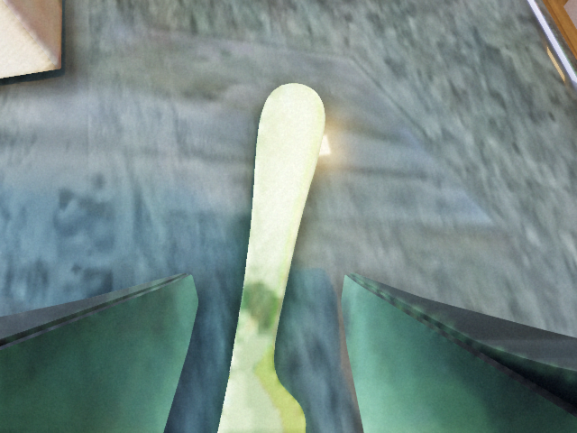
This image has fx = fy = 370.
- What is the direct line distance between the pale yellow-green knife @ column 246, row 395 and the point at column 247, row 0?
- 14.8 cm
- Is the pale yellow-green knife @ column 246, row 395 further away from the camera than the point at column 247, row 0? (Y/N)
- N
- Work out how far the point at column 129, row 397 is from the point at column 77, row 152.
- 9.6 cm
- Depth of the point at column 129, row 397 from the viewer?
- 6.1 cm
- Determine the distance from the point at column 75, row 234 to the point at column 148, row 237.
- 2.3 cm
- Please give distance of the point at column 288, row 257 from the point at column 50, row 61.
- 10.8 cm
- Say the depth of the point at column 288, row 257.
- 10.9 cm
